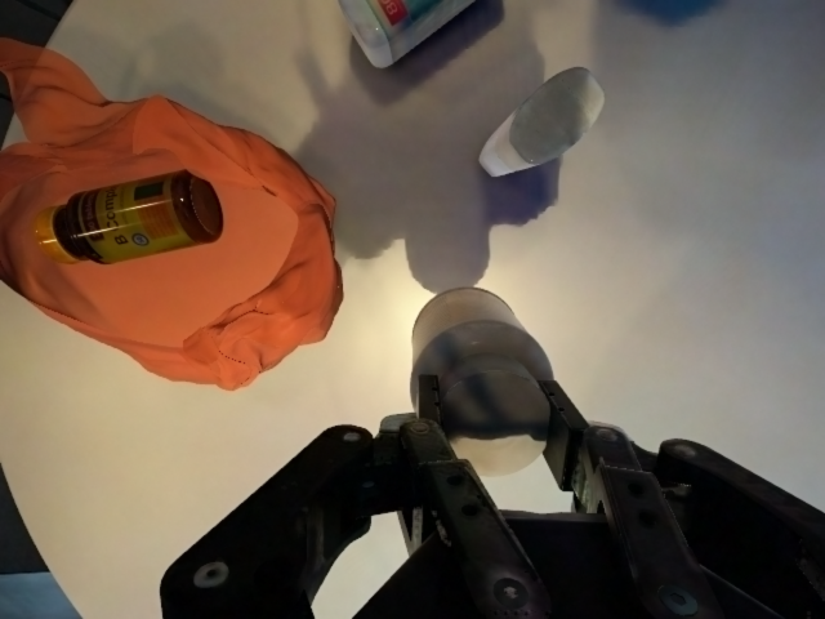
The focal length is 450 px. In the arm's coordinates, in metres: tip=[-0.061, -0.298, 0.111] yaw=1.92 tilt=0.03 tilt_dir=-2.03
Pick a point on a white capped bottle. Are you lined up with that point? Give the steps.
White capped bottle: pixel (460, 314)
Spot straight below the gripper: (473, 366)
Error right in the image ≈ -0.009 m
Error up in the image ≈ 0.028 m
Image right, in the arm's axes = (cos(yaw), sin(yaw)) = (cos(1.92), sin(1.92)) = (-0.342, 0.940)
Image up, in the arm's axes = (-sin(yaw), cos(yaw)) = (-0.940, -0.342)
Move = error right × image right + error up × image up = -0.009 × (-0.342, 0.940) + 0.028 × (-0.940, -0.342) = (-0.023, -0.018) m
Target = tip + move = (-0.061, -0.298) + (-0.023, -0.018) = (-0.084, -0.316) m
Length of the move = √((-0.023)² + (-0.018)²) = 0.029 m
Lined up (within 0.02 m)? 0.029 ≥ 0.02, so no
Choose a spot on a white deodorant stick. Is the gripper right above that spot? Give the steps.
White deodorant stick: pixel (499, 167)
Spot straight below the gripper: (473, 366)
Error right in the image ≈ 0.017 m
Error up in the image ≈ 0.094 m
Image right, in the arm's axes = (cos(yaw), sin(yaw)) = (cos(1.92), sin(1.92)) = (-0.342, 0.940)
Image up, in the arm's axes = (-sin(yaw), cos(yaw)) = (-0.940, -0.342)
Move = error right × image right + error up × image up = 0.017 × (-0.342, 0.940) + 0.094 × (-0.940, -0.342) = (-0.094, -0.016) m
Target = tip + move = (-0.061, -0.298) + (-0.094, -0.016) = (-0.155, -0.314) m
Length of the move = √((-0.094)² + (-0.016)²) = 0.095 m
Lined up (within 0.02 m)? 0.095 ≥ 0.02, so no
